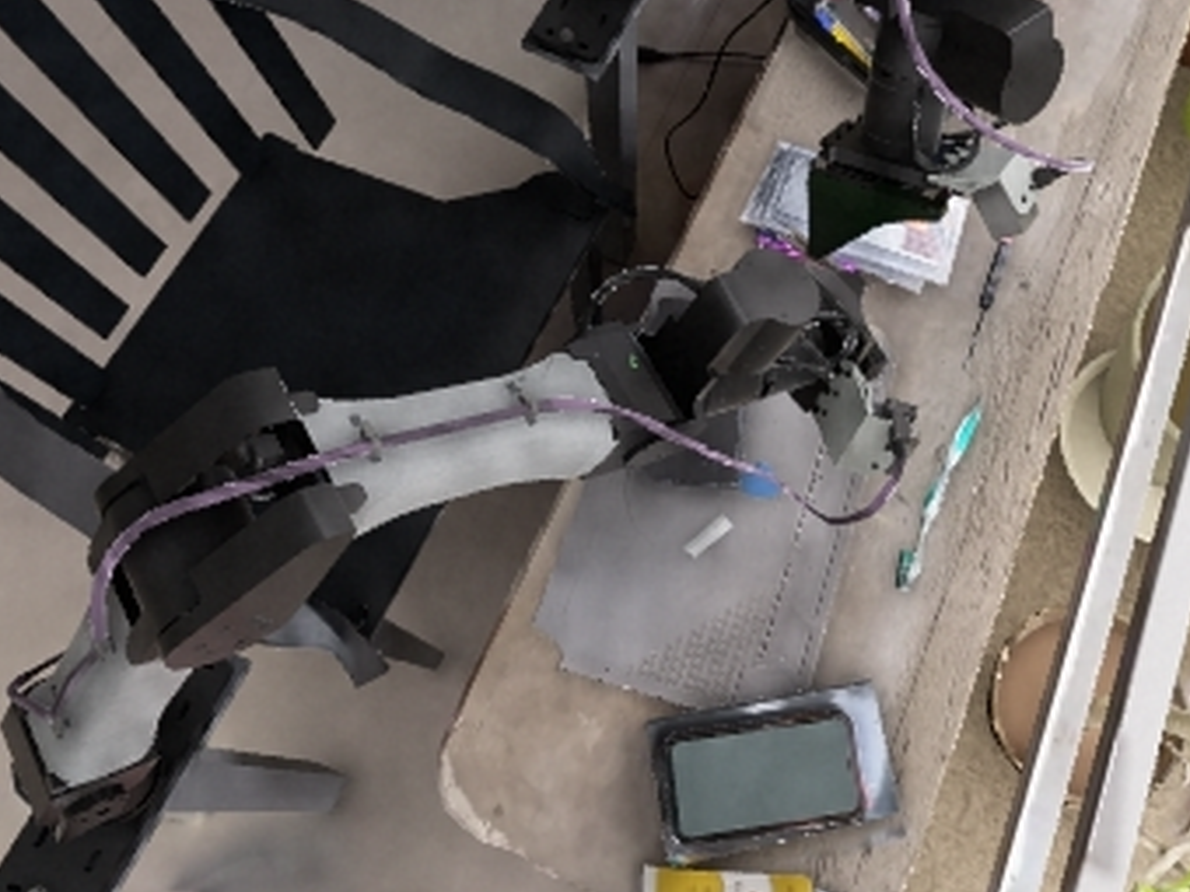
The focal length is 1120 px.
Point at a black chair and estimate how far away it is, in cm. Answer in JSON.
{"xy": [295, 236], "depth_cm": 118.4}
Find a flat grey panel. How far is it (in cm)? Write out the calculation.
Position in the image: (761, 610)
Opposite edges: (560, 551), (825, 622)
Apparent size = √((825 - 560)² + (622 - 551)²) = 274 px
True size ≈ 22.1 cm
Depth = focal length × true size / apparent size = 1120 × 22.1 / 274 = 90.3 cm
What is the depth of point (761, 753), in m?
0.836
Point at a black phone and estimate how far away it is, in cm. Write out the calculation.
Position in the image: (757, 757)
Opposite edges: (665, 792), (860, 761)
Apparent size = √((860 - 665)² + (792 - 761)²) = 197 px
True size ≈ 14.7 cm
Depth = focal length × true size / apparent size = 1120 × 14.7 / 197 = 83.6 cm
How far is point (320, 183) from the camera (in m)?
1.208
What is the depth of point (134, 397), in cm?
111.0
